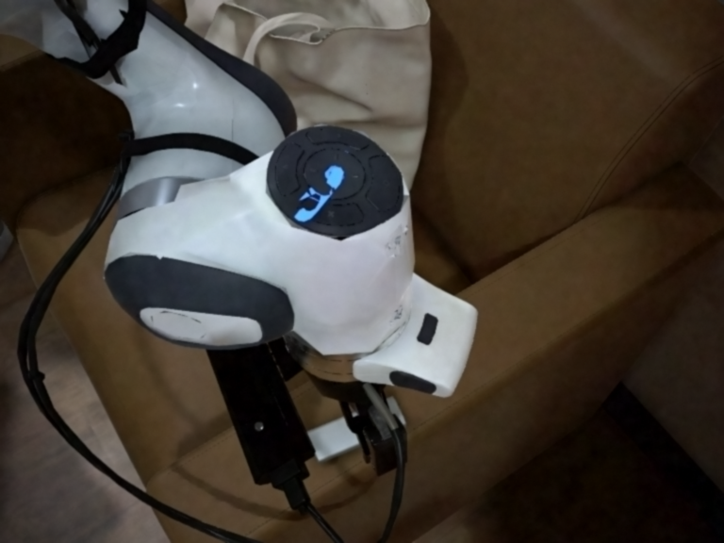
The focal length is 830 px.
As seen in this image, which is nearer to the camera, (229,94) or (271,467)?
(229,94)

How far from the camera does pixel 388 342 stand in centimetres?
52.4

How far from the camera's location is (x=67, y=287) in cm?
113.1

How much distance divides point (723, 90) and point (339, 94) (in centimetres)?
41.9

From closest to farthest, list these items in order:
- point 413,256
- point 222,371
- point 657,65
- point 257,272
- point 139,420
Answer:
point 257,272 → point 413,256 → point 222,371 → point 657,65 → point 139,420

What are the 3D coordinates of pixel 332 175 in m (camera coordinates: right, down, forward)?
(-0.015, -0.049, 0.421)

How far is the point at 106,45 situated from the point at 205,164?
8.1cm

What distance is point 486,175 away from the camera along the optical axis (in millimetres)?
1009

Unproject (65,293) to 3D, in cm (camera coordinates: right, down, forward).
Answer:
(-40.6, 3.0, 113.2)

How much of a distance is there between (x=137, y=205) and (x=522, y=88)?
589 millimetres

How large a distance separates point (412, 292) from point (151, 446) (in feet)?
2.022

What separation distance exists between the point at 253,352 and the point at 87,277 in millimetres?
634

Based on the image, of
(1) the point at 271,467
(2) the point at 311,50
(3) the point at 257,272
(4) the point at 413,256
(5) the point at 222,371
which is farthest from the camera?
(2) the point at 311,50

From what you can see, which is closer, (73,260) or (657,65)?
(73,260)

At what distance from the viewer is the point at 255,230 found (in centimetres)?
42.6

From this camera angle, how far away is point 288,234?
413mm

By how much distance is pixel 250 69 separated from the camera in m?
0.507

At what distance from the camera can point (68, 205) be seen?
3.899ft

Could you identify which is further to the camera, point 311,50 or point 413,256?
point 311,50

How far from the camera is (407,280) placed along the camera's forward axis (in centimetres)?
47.9

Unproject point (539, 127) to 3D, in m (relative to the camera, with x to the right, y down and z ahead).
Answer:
(0.200, -0.162, 0.929)

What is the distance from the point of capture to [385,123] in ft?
3.443

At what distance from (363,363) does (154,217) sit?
0.161 m
